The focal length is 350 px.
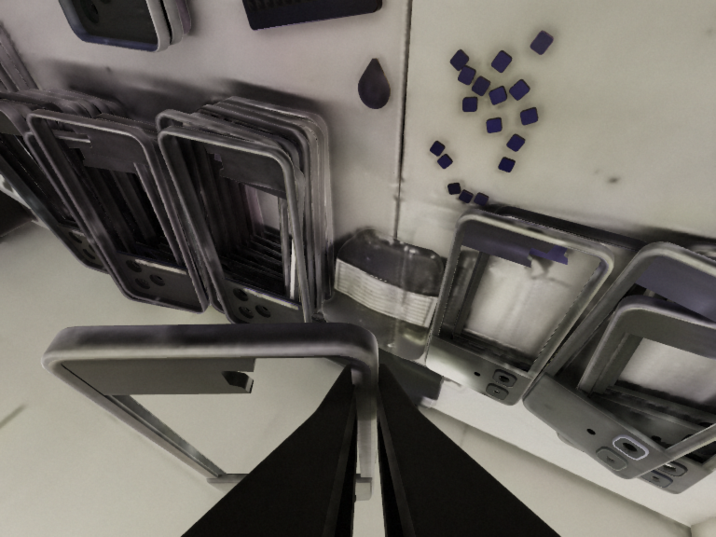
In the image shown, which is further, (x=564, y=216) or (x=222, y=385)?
(x=564, y=216)

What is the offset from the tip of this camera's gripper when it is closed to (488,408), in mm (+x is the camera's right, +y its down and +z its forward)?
(129, 105, 238)

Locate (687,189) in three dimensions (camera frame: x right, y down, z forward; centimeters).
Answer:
(14.9, -3.6, 15.8)

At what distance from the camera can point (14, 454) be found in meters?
0.379

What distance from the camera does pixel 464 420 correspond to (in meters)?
0.389

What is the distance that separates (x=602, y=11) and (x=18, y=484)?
0.592 meters

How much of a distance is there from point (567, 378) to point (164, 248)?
37.2 centimetres

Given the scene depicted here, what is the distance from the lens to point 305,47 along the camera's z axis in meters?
0.199

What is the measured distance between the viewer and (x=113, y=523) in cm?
33.3

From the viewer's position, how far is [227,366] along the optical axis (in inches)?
3.34

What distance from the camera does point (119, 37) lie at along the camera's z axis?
0.222 metres

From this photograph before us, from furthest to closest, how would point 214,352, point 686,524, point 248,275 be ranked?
point 686,524 → point 248,275 → point 214,352

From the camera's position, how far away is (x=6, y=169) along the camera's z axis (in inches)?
11.90

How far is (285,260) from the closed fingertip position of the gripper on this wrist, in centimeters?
15.7

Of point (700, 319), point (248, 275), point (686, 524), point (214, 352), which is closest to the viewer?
point (214, 352)

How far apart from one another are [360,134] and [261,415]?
33.3 centimetres

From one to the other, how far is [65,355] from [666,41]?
0.218 metres

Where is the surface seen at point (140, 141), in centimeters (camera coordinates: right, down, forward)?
(-13.1, -7.6, 20.9)

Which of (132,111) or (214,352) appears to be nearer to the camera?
(214,352)

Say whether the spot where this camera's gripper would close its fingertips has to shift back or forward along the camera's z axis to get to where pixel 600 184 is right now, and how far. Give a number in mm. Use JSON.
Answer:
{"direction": "forward", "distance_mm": 60}

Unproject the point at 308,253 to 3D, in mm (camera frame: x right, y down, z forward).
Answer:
(-37, -11, 260)

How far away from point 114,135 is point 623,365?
1.163 ft

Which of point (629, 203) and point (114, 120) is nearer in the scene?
point (629, 203)

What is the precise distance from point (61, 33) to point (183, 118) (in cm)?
20.2

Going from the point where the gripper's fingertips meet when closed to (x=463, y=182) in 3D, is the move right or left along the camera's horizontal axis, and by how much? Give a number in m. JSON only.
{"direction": "right", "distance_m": 0.060}

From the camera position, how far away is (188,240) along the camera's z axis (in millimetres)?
285

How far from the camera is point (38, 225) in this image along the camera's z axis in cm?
67.1
